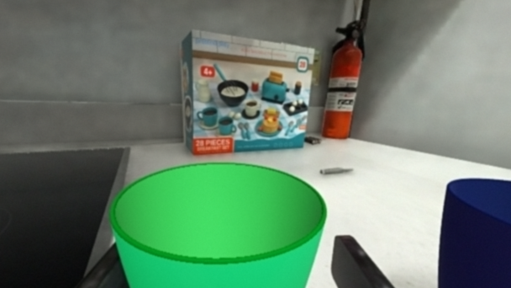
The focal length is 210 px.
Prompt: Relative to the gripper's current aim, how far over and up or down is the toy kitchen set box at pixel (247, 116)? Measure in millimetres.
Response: 19 to the right, 24 up

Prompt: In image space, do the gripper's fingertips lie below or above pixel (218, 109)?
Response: Below.

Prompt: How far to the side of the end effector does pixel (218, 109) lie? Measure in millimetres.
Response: 41 to the left

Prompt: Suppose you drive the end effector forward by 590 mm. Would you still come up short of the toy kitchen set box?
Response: No.

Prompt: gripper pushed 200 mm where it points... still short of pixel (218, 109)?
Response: Yes.

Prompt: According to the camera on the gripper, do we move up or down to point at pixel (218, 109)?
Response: up

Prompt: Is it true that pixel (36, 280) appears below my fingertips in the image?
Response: Yes.

